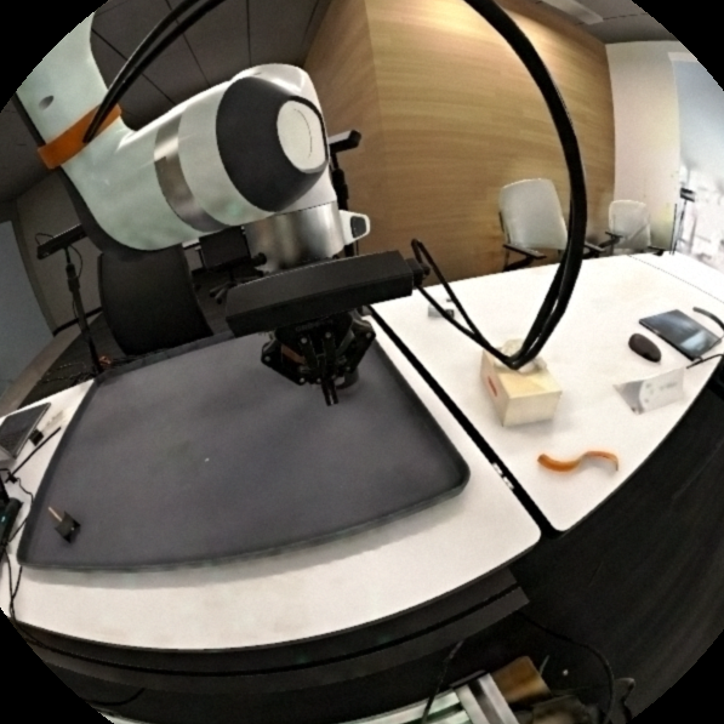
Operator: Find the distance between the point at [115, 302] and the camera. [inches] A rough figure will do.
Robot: 41 in
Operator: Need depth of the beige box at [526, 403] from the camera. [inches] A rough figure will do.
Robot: 16 in
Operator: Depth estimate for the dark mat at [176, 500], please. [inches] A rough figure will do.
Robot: 15 in
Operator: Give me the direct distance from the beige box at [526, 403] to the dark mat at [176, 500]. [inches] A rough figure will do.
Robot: 21 in
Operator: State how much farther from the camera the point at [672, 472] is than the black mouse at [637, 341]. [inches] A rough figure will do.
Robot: 12 in
